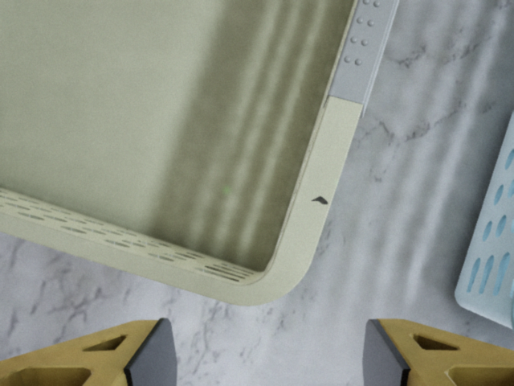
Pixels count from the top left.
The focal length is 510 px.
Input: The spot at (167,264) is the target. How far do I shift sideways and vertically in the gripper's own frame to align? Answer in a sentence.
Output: To center the spot at (167,264) on the tool axis, the gripper moves 0.029 m to the left and 0.017 m down.
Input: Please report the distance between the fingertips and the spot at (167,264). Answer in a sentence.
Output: Distance from the claw tips to the spot at (167,264) is estimated at 0.056 m.
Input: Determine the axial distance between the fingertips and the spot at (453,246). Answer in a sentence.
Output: The spot at (453,246) lies ahead of the gripper tips, along the gripper axis, by 0.113 m.
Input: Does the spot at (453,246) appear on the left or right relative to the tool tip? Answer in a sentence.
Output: In this image, the spot at (453,246) sits on the gripper's right.
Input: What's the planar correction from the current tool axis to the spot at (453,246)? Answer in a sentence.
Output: The in-plane displacement from the gripper axis to the spot at (453,246) amounts to 0.079 m to the right and 0.056 m down.
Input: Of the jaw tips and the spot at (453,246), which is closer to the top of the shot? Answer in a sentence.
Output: The spot at (453,246) is closer to the top edge than the jaw tips.
